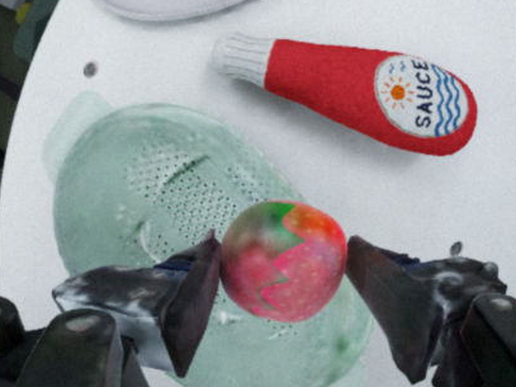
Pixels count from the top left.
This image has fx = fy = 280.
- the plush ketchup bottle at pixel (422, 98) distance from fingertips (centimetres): 14.6
